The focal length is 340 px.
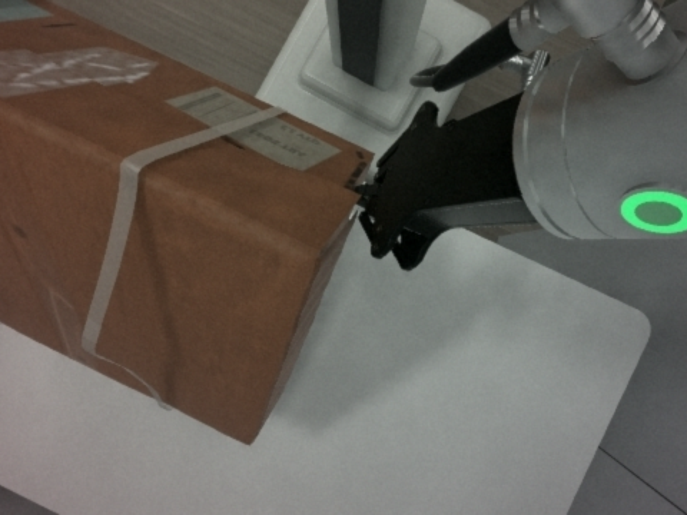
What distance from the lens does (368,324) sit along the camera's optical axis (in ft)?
1.504

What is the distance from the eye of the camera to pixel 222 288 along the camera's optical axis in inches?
7.84

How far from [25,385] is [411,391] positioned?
1.753 feet

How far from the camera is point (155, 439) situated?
18.45 inches

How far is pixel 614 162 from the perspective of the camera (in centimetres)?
7.4

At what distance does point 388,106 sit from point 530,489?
829 millimetres

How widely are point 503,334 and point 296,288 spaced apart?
0.374m

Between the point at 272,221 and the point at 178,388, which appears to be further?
the point at 178,388

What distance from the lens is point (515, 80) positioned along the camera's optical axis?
1183 mm

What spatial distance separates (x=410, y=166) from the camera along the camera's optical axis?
6.77 inches

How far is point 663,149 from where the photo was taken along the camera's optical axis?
2.61 inches

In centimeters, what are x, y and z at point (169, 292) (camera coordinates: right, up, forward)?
(-11.2, -2.3, 22.1)

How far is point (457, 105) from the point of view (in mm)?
1191

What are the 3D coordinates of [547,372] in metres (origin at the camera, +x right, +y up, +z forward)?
(0.276, -0.155, 0.448)

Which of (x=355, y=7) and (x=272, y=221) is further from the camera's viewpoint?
(x=355, y=7)

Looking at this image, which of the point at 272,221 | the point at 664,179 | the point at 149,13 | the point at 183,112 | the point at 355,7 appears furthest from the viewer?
the point at 149,13

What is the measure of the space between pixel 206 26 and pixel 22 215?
4.351ft
